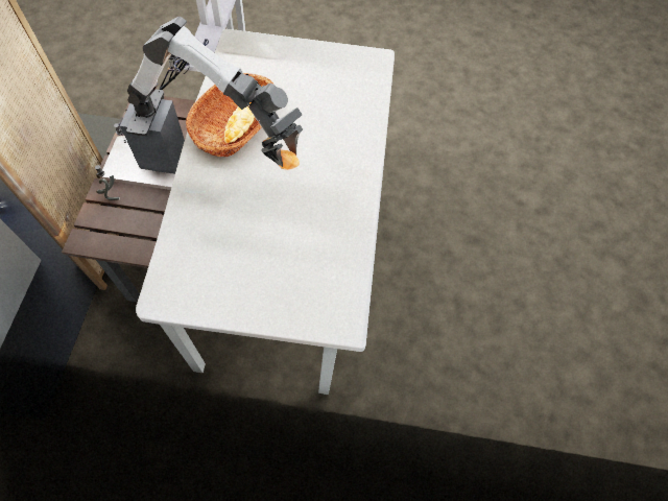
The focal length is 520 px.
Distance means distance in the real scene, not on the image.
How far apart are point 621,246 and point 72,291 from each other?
8.351 ft

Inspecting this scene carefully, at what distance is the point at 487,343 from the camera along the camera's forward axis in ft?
7.35

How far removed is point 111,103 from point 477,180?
1998 mm

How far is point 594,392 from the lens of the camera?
85.28 inches

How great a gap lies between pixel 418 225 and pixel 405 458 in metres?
1.06

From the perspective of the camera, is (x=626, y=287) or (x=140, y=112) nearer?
(x=140, y=112)

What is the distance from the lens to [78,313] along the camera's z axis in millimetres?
2198

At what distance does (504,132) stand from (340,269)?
68.49 inches

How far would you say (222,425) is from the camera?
2.02m

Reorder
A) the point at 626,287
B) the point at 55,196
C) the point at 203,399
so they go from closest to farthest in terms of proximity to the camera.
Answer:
1. the point at 55,196
2. the point at 203,399
3. the point at 626,287

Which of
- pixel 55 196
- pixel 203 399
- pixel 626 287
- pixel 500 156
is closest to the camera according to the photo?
pixel 55 196

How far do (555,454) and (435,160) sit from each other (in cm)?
145.9

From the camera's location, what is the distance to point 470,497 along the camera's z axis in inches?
76.86

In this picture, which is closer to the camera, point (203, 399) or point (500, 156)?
point (203, 399)

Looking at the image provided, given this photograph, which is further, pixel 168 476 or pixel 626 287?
pixel 626 287

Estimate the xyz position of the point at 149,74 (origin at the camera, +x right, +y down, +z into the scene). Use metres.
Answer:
(-0.544, -0.519, 1.499)

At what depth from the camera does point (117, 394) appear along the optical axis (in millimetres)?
2052

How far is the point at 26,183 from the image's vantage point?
62.95 inches

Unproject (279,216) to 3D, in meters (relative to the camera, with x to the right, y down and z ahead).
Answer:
(-0.167, -0.103, 1.559)

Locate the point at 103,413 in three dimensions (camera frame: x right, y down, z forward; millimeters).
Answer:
(-916, 650, 2013)

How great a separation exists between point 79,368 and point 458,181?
1959 mm

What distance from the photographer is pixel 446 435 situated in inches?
80.77

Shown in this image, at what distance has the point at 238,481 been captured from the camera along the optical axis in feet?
6.33
